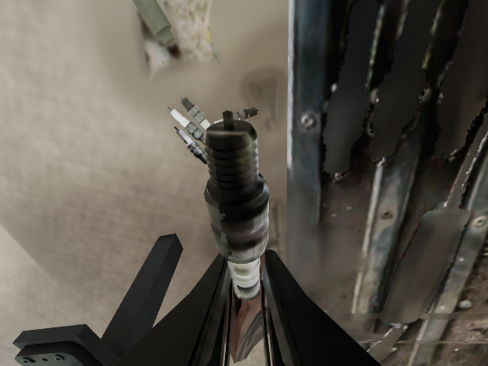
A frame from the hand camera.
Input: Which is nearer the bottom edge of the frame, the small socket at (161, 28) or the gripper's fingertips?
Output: The gripper's fingertips are nearer the bottom of the frame than the small socket at (161, 28).
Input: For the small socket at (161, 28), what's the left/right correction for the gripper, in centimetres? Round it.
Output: Roughly 11 cm left.
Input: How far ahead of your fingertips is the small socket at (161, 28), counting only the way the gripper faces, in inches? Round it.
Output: Close to 10 in.
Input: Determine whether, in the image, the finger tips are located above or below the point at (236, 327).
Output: In the image, the finger tips are above the point at (236, 327).
